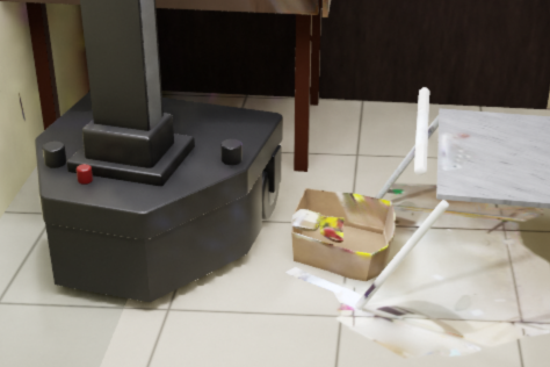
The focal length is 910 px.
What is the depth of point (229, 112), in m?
2.521
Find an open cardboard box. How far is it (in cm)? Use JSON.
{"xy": [346, 229], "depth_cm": 254.2}
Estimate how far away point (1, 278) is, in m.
2.323
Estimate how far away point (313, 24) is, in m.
3.091
